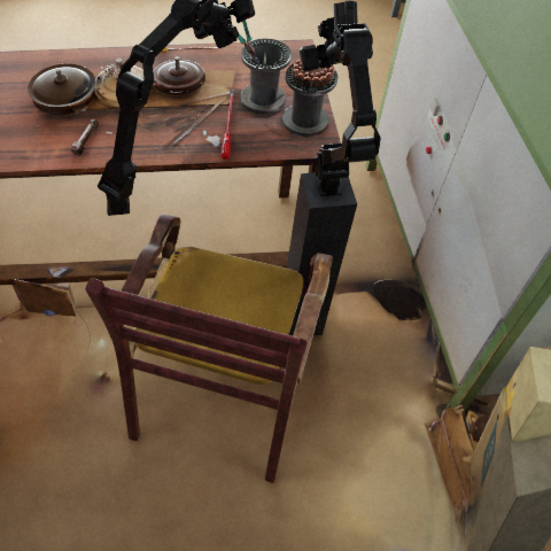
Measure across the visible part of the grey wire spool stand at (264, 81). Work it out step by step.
Physical span ≈ 23.6 cm
Edge pixels: (264, 114), (266, 37)
Span in the image = √((266 − 264)² + (114 − 37)²) = 77 px
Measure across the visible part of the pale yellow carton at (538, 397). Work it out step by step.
Physical span ≈ 23.4 cm
Edge pixels: (532, 346), (543, 435)
Span in the image = √((543 − 532)² + (435 − 346)²) = 90 px
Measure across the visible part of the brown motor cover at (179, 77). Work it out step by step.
Physical span ≈ 12.5 cm
Edge pixels: (179, 57), (179, 95)
Span in the image = 95 − 57 = 38 px
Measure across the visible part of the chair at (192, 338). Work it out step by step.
Physical span ≈ 53.0 cm
Edge pixels: (98, 313), (303, 369)
Span in the image = √((303 − 98)² + (369 − 313)²) = 213 px
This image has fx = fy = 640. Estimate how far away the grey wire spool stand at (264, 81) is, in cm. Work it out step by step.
Depth = focal length × physical span ÷ span in the image = 640 × 23.6 ÷ 77 = 196.2 cm
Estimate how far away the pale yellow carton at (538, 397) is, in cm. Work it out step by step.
Depth = focal length × physical span ÷ span in the image = 640 × 23.4 ÷ 90 = 166.4 cm
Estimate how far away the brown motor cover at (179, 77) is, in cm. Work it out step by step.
Depth = focal length × physical span ÷ span in the image = 640 × 12.5 ÷ 38 = 210.5 cm
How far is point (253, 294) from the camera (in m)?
2.010
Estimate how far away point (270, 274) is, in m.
2.048
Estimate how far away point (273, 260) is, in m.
2.430
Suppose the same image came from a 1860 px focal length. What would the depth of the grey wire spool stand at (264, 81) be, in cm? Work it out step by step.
Depth = focal length × physical span ÷ span in the image = 1860 × 23.6 ÷ 77 = 570.1 cm
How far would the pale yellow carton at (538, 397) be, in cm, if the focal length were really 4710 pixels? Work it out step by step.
Depth = focal length × physical span ÷ span in the image = 4710 × 23.4 ÷ 90 = 1224.6 cm
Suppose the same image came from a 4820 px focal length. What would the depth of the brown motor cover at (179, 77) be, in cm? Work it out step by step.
Depth = focal length × physical span ÷ span in the image = 4820 × 12.5 ÷ 38 = 1585.5 cm
